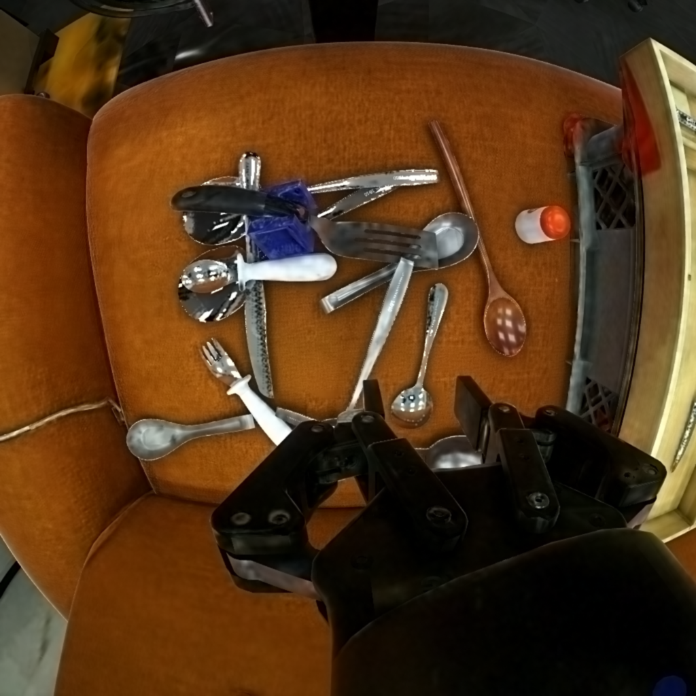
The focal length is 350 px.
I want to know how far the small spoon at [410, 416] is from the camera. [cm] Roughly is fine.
roughly 33 centimetres
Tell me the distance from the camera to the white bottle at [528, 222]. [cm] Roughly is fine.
roughly 26 centimetres
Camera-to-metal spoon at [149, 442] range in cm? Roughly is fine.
roughly 34 centimetres
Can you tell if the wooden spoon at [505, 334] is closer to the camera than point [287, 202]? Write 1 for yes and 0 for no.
0
